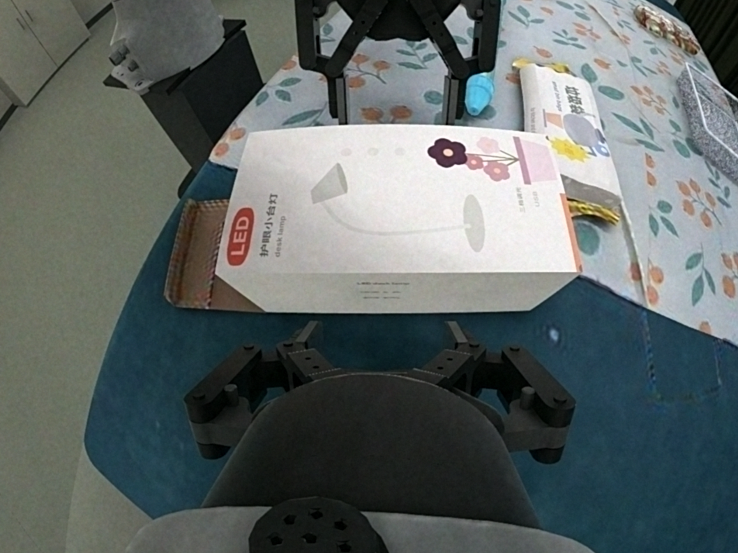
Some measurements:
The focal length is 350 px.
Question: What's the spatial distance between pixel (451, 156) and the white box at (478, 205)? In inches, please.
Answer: 1.4

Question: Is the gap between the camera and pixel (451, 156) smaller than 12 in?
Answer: yes

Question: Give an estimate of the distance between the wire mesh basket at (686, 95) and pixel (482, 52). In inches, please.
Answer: 18.5

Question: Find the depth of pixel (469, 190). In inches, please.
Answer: 7.1

